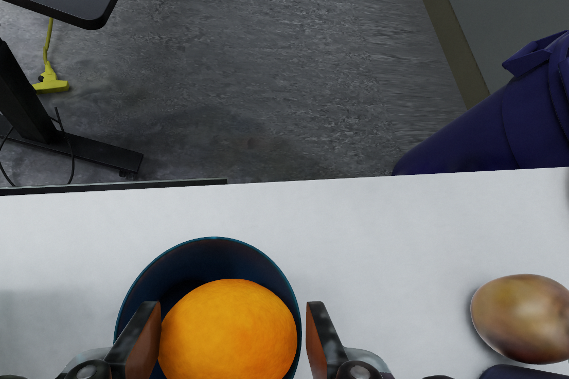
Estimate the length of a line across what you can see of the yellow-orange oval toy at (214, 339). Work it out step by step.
True span: about 5.5 cm
Opposite edges: (161, 333), (296, 349)
Apparent span = sqrt((296 - 161)^2 + (349 - 333)^2) = 136 px
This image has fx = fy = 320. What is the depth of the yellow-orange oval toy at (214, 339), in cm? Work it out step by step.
Distance from the camera = focal length * true span / apparent span = 320 * 5.5 / 136 = 12.9 cm
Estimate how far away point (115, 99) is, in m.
1.18
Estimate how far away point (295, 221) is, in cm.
25.3
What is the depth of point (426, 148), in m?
1.24
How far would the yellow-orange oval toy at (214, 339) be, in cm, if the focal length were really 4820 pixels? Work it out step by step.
Distance from the camera = focal length * true span / apparent span = 4820 * 5.5 / 136 = 194.9 cm
